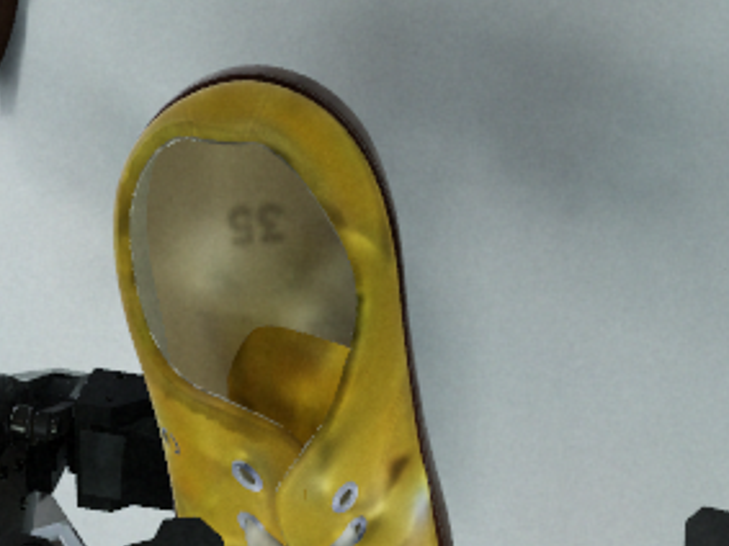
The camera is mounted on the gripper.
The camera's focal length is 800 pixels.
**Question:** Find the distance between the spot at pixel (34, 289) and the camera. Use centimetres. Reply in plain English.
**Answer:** About 65.8cm.

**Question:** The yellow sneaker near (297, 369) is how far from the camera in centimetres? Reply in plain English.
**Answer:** Roughly 16.2cm.

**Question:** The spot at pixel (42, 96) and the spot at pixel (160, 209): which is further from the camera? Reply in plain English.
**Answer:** That's the spot at pixel (42, 96).

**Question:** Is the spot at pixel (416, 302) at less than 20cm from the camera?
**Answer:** No.

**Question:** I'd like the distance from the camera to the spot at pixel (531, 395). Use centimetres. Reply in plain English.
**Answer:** I'd estimate 30.2cm.

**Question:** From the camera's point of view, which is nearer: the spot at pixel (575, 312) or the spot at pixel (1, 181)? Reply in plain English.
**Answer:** The spot at pixel (575, 312) is closer.

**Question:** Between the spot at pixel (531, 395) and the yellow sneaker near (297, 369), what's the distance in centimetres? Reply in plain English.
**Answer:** I get 16.2cm.

